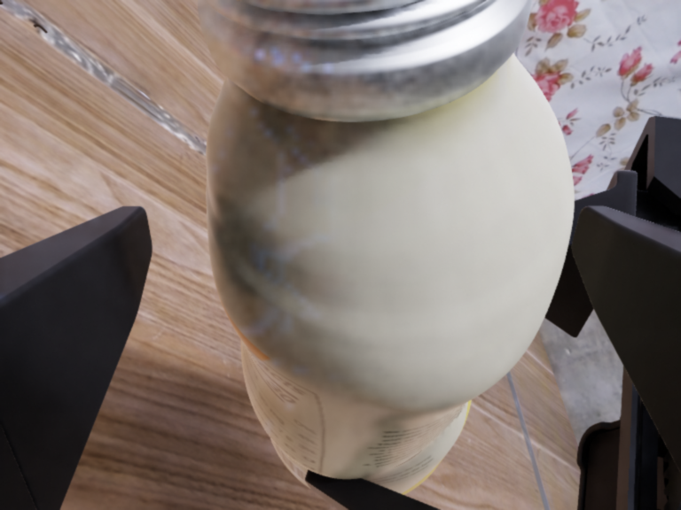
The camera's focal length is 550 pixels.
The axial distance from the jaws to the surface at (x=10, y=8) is 25 cm.
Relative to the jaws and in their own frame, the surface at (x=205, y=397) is 7 cm to the left, 17 cm down and 12 cm forward.
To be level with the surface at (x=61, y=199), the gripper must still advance 16 cm.
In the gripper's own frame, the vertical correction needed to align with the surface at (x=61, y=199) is 7 cm down.
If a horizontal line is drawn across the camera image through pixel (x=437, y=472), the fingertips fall above it.
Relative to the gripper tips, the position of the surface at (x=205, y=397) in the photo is lower.
